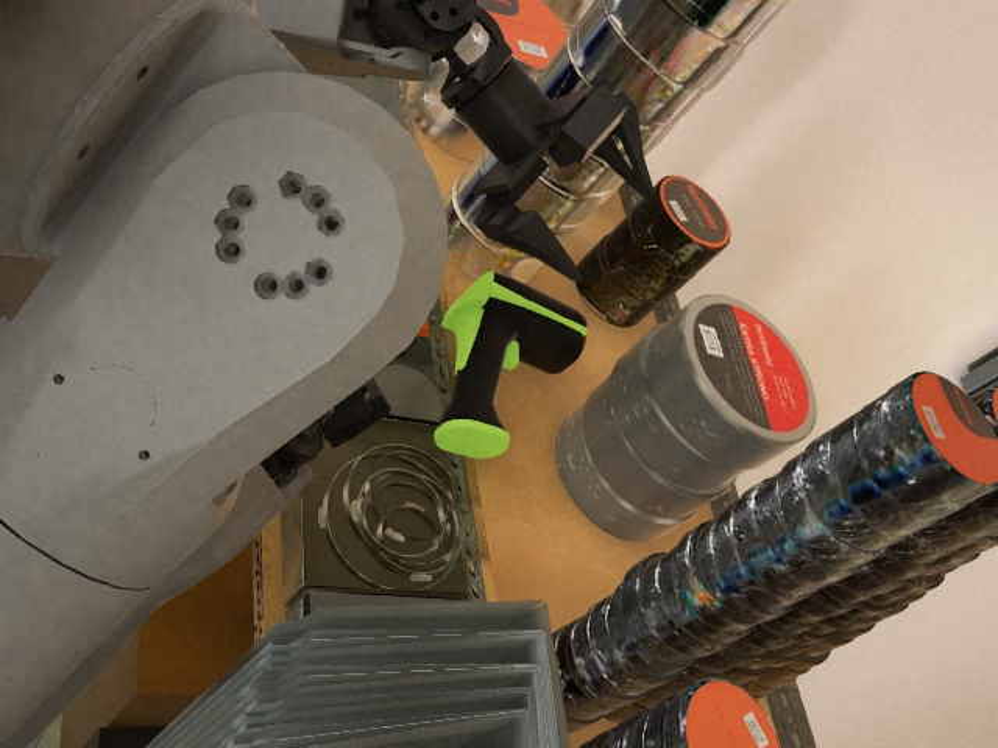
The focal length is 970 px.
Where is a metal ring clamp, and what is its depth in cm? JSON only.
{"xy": [421, 482], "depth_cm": 140.9}
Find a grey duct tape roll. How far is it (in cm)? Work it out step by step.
Pixel: (769, 399)
Opposite edges: (673, 316), (787, 450)
Span in the image = sqrt((787 - 673)**2 + (450 - 316)**2) = 176 px
Actual span ~ 14.5 cm
Distance = focal length * actual span / span in the image = 970 * 14.5 / 176 = 79.9 cm
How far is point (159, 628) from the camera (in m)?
1.295
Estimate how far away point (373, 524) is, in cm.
138.0
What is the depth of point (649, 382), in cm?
81.9
